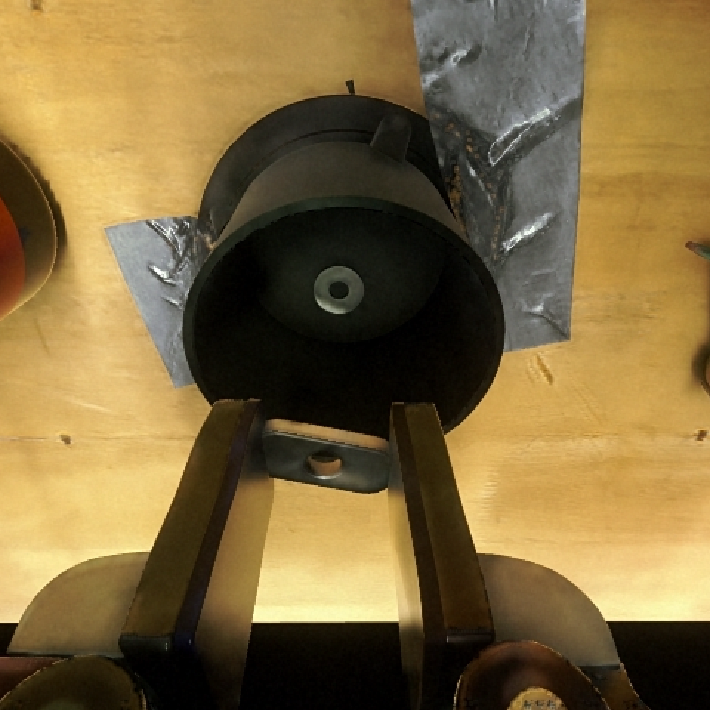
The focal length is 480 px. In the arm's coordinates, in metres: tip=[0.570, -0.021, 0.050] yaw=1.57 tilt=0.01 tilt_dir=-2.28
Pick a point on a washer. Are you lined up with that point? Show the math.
Washer: at (349, 303)
Spot straight below the gripper: (338, 242)
Error right in the picture ≈ 0.004 m
Error up in the picture ≈ -0.022 m
Picture right, in the arm's axes = (cos(yaw), sin(yaw)) = (cos(1.57), sin(1.57)) = (0.001, 1.000)
Picture up, in the arm's axes = (-sin(yaw), cos(yaw)) = (-1.000, 0.001)
Move = error right × picture right + error up × picture up = 0.004 × (0.001, 1.000) + (-0.022) × (-1.000, 0.001) = (0.022, 0.004) m
Goal = tip + move = (0.570, -0.021) + (0.022, 0.004) = (0.592, -0.017) m
Length of the move = √(0.022² + 0.004²) = 0.022 m
Lined up (within 0.02 m)? 0.022 ≥ 0.02, so no
